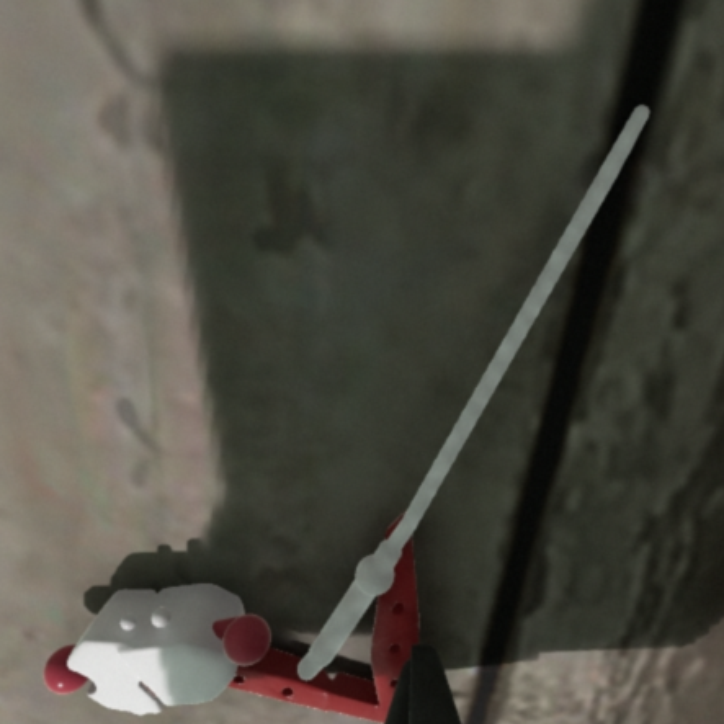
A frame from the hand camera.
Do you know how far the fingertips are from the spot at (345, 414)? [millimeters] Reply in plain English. The spot at (345, 414) lies roughly 42 mm from the fingertips.
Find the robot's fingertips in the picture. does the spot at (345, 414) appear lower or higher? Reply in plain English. The spot at (345, 414) is higher in the picture.
